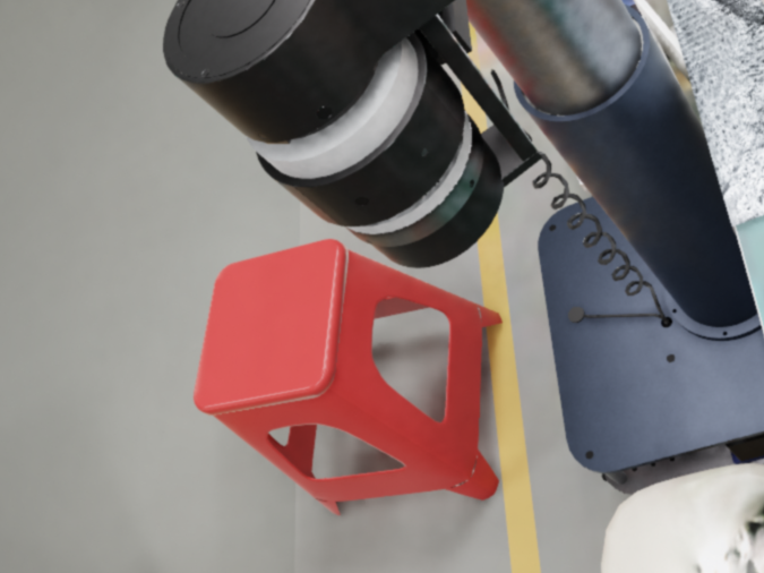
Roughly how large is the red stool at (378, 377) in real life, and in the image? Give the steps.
True span ≈ 51.5 cm
Endpoints: (196, 374), (481, 380)
Span in the image = √((481 - 196)² + (380 - 374)²) = 285 px
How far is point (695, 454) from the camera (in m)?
1.492
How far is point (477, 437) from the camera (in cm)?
176.0
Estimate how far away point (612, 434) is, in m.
1.427
